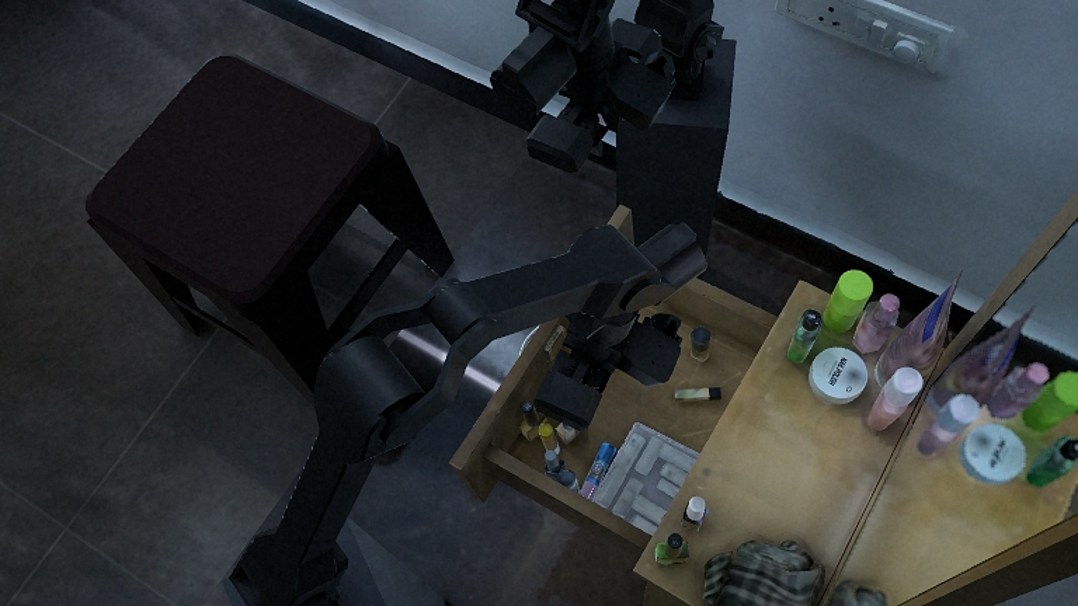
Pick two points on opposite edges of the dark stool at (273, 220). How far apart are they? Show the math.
Actual size ≈ 43.6 cm
Opposite edges: (159, 113), (364, 306)
Size in pixels = sqrt((364 - 159)^2 + (306 - 113)^2) = 282 px
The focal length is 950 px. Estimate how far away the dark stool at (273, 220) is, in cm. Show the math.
Depth = focal length * actual size / size in pixels = 950 * 43.6 / 282 = 146.9 cm
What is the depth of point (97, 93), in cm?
207.6
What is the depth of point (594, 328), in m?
0.863
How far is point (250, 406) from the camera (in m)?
1.742
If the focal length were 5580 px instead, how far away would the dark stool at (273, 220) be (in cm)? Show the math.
Depth = focal length * actual size / size in pixels = 5580 * 43.6 / 282 = 862.7 cm
